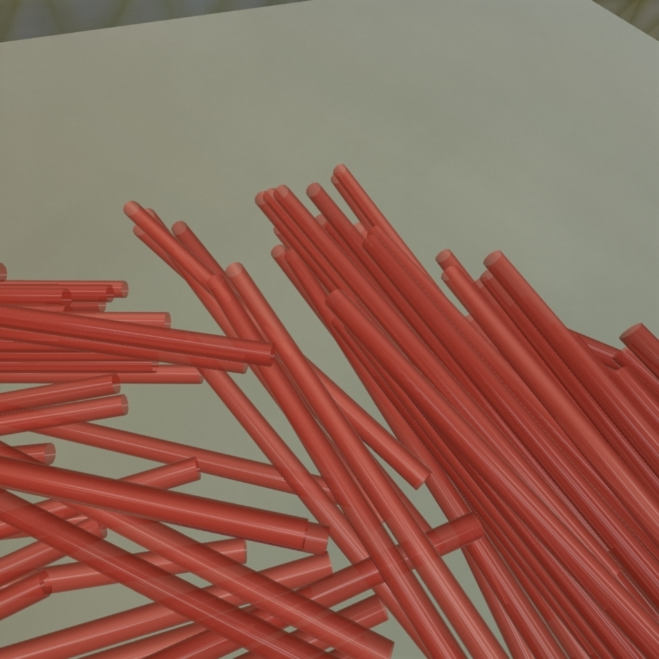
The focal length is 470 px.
The camera is separated from the spot at pixel 112,185 by eighteen centimetres.
The z-distance from the camera to the red straw at 462,620 is eight centimetres.
The distance separating the spot at pixel 33,221 and the red straw at 462,620 is roughly eighteen centimetres.
A string stretched from the spot at pixel 587,127 to the spot at pixel 260,150 would measure fifteen centimetres.
Depth-wise, of the spot at pixel 649,168 and the spot at pixel 221,425, the nearer is the spot at pixel 221,425.
The Euclidean distance from the spot at pixel 221,425 to the spot at pixel 649,168 measures twenty centimetres.
